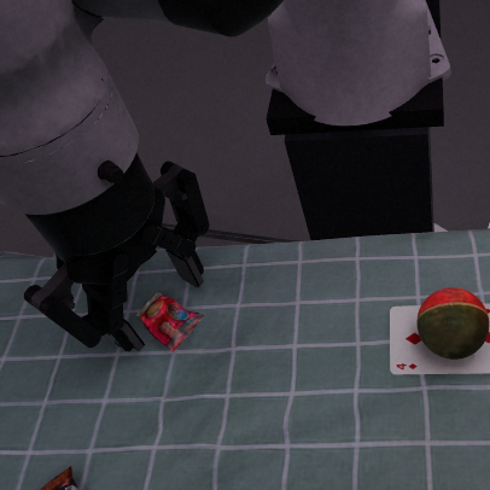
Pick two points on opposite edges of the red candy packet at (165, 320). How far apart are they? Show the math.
Physical size ≈ 3.1 cm
Edge pixels: (153, 335), (179, 305)
Size in pixels = √((179 − 153)² + (335 − 305)²) = 40 px
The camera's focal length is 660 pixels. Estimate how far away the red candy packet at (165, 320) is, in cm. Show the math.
Distance from the camera = focal length × physical size / size in pixels = 660 × 3.1 / 40 = 51.1 cm
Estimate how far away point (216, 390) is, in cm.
48.0
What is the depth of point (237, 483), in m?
0.43
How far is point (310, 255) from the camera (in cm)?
54.4
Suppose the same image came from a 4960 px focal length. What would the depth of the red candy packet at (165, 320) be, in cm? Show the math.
Distance from the camera = focal length × physical size / size in pixels = 4960 × 3.1 / 40 = 384.4 cm
